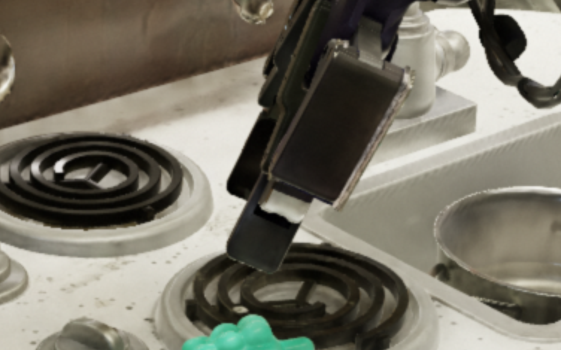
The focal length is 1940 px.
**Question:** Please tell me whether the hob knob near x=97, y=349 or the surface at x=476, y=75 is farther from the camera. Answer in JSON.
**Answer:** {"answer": "surface at x=476, y=75"}

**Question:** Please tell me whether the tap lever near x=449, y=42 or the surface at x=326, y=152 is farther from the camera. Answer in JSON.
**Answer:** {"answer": "tap lever near x=449, y=42"}

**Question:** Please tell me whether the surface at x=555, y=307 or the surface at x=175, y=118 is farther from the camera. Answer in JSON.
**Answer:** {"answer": "surface at x=175, y=118"}

